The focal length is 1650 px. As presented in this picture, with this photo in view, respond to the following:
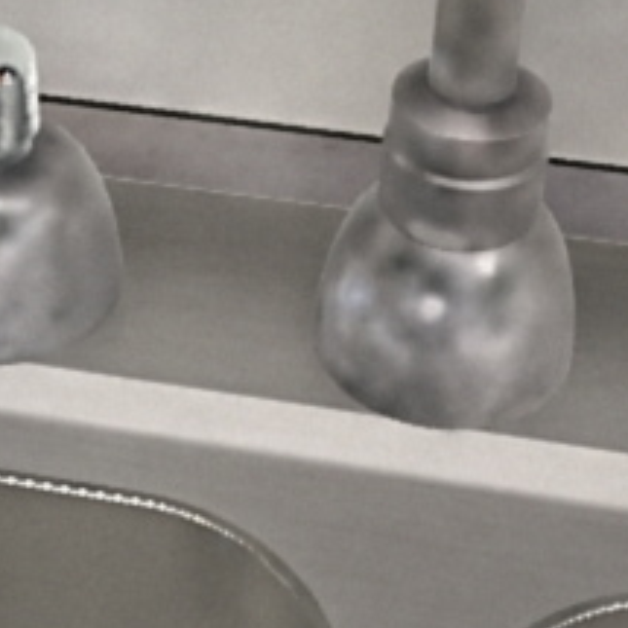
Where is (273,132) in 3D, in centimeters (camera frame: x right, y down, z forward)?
(-1.1, -4.8, 43.9)

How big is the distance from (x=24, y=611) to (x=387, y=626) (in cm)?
9.1

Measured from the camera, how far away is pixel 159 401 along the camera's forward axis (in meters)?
0.358

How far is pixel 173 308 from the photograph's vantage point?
0.378 meters

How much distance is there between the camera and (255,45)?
422mm

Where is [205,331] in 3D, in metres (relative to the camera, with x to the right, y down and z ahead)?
(-0.024, 0.004, 0.372)

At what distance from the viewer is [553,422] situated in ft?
1.171

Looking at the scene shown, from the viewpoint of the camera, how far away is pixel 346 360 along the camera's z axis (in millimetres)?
355

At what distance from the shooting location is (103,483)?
346mm

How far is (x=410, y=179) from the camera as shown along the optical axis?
330 millimetres

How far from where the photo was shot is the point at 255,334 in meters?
0.373

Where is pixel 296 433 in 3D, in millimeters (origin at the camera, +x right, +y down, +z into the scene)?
(-4, 25, 355)

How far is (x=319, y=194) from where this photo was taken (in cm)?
41.9
